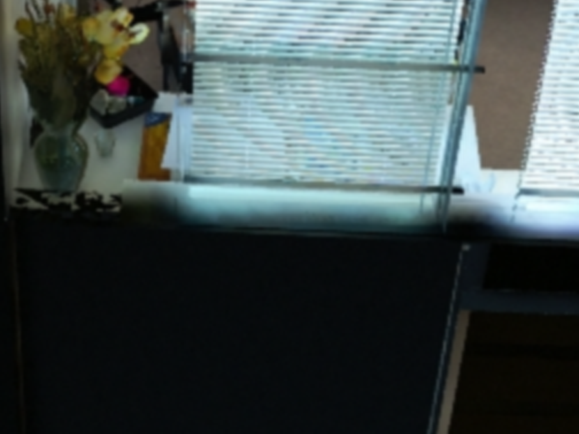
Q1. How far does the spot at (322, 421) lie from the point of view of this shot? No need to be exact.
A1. 469 centimeters

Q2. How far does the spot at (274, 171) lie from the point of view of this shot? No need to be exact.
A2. 418 centimeters

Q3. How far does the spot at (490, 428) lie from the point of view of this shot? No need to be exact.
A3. 479 centimeters

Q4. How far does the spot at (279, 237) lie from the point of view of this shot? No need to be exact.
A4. 424 centimeters

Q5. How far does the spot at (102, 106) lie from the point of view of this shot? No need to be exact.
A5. 439 centimeters

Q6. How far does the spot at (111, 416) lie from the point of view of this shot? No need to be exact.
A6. 468 centimeters

